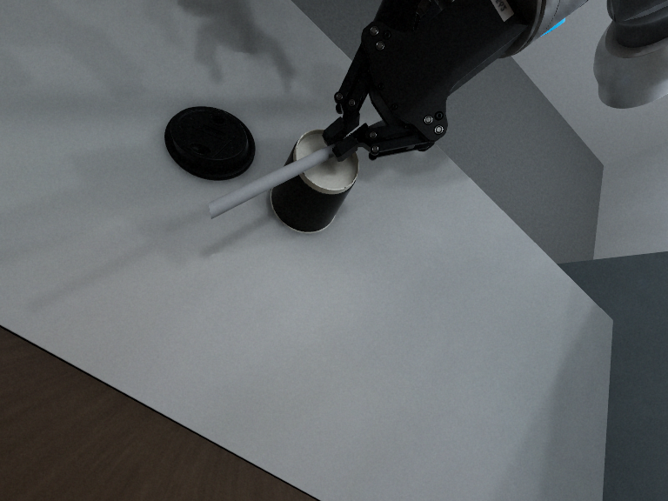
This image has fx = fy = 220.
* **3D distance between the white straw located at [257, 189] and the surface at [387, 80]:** 4.6 in
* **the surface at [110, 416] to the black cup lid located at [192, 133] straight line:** 9.8 in
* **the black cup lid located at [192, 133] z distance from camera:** 8.7 in
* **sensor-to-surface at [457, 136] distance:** 64.0 in
